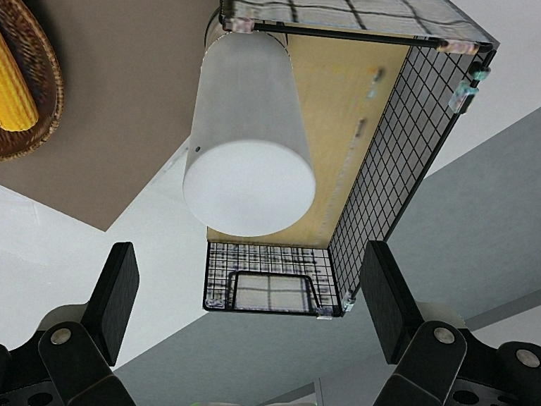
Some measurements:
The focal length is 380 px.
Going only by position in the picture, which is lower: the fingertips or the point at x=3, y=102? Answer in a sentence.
In the picture, the fingertips appear lower than the point at x=3, y=102.

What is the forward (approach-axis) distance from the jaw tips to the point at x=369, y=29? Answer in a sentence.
In the pointing direction, the distance still to close between the jaws and the point at x=369, y=29 is 10.9 centimeters.

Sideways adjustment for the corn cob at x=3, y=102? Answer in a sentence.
To line the gripper up with the corn cob at x=3, y=102, it needs to move 28.4 centimeters to the left.

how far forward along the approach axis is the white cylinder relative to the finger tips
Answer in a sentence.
In the pointing direction, the distance still to close between the jaws and the white cylinder is 4.2 centimeters.

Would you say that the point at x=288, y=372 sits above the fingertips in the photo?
No.

